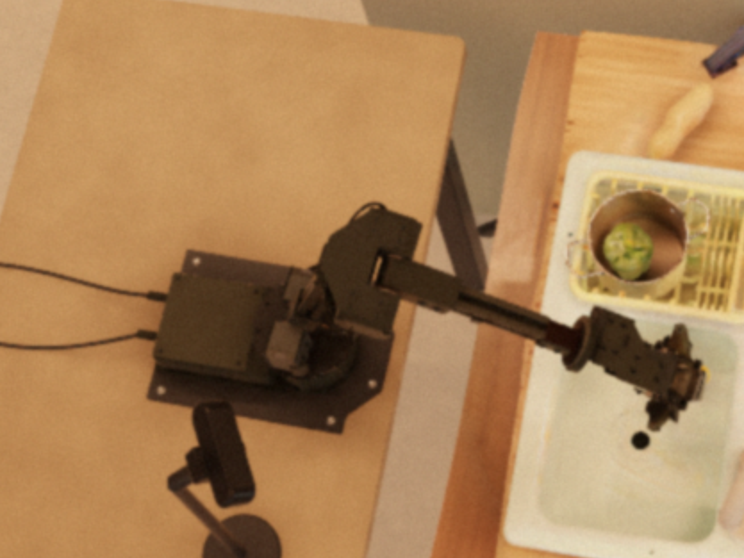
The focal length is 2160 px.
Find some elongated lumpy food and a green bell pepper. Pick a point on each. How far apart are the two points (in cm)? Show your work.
Elongated lumpy food: pixel (668, 138), depth ≈ 217.7 cm
Green bell pepper: pixel (637, 245), depth ≈ 205.7 cm
Offset across the image ≈ 10.1 cm
Depth offset = 217.7 − 205.7 = 12.0 cm
Straight-line distance = √(offset across the image² + depth offset²) = √(10.1² + 12.0²) = 15.7 cm
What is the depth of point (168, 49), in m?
2.31
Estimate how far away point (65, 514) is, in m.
2.10
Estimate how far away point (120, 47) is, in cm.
231.4
